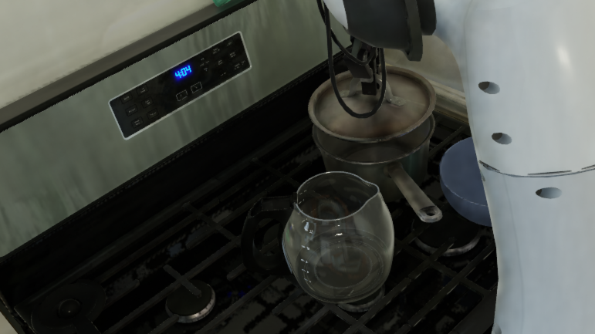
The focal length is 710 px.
### Measured side to side, is the glass coffee carafe larger than 0.089m? Return JSON.
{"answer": true}

### Give me the range from the camera to the glass coffee carafe. I need it in m. Return JSON.
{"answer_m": 0.895}

